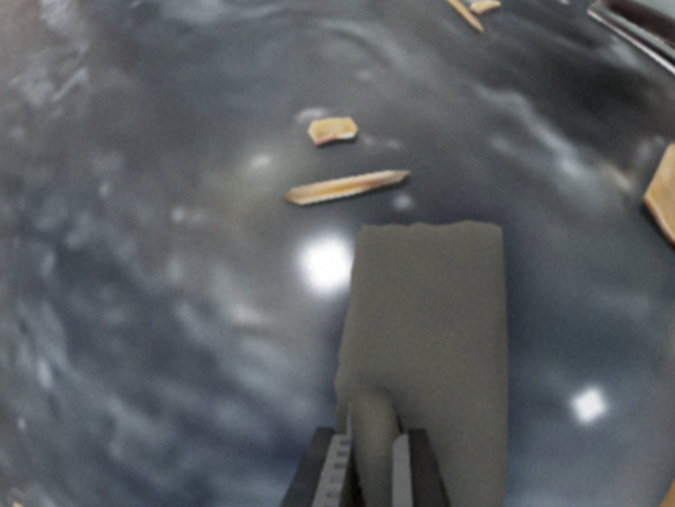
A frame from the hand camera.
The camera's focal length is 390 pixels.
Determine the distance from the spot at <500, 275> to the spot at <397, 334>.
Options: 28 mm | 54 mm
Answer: 28 mm
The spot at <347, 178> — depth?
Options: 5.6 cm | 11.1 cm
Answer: 11.1 cm
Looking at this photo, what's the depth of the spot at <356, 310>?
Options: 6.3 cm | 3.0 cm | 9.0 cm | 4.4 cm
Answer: 9.0 cm
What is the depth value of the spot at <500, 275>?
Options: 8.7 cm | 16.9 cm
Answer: 8.7 cm
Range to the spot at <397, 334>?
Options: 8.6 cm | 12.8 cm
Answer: 8.6 cm
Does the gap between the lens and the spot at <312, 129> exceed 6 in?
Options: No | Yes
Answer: No
